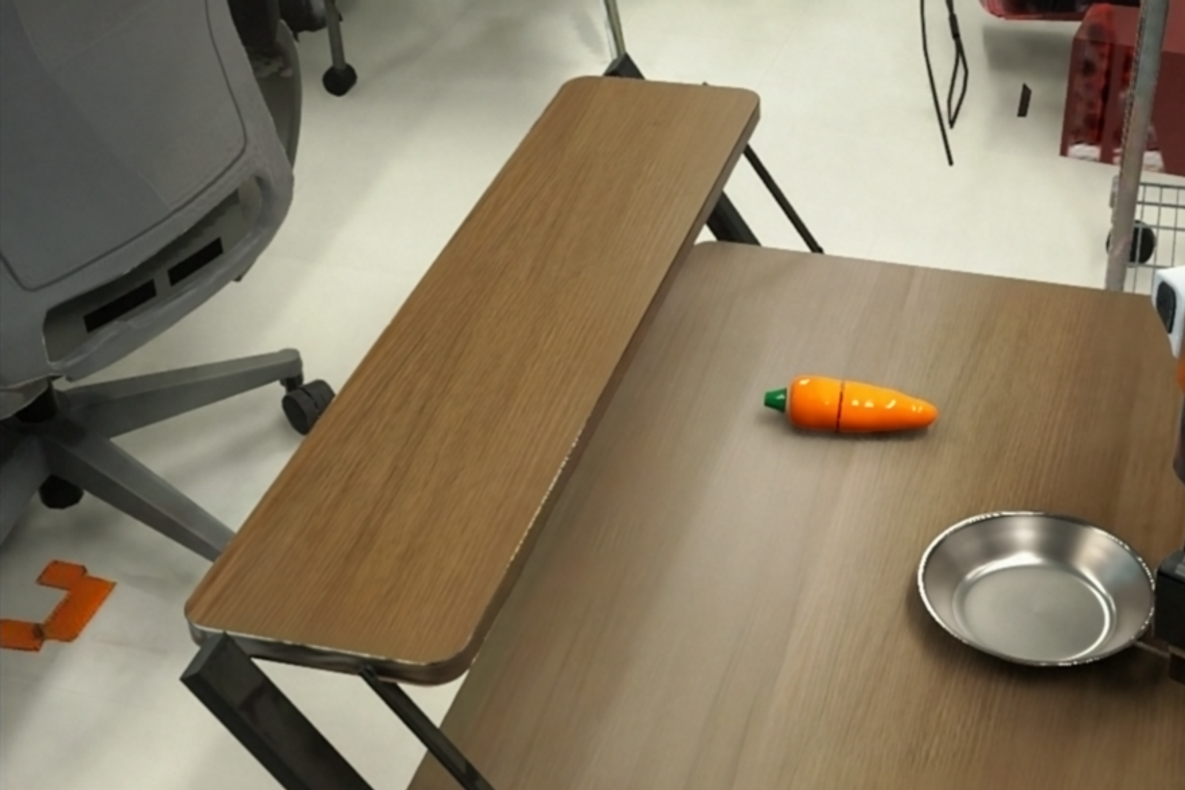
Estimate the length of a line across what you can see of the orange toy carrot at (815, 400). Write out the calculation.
True size ~ 3.4 cm
Opposite edges: (813, 429), (817, 377)
Apparent size = sqrt((817 - 813)**2 + (429 - 377)**2) = 52 px
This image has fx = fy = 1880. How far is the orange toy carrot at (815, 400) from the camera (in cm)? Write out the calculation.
Depth = focal length * true size / apparent size = 1880 * 3.4 / 52 = 122.9 cm
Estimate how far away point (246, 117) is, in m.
1.98
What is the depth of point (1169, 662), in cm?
102.1
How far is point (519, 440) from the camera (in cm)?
103.0
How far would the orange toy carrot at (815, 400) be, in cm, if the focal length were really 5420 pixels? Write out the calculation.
Depth = focal length * true size / apparent size = 5420 * 3.4 / 52 = 354.4 cm
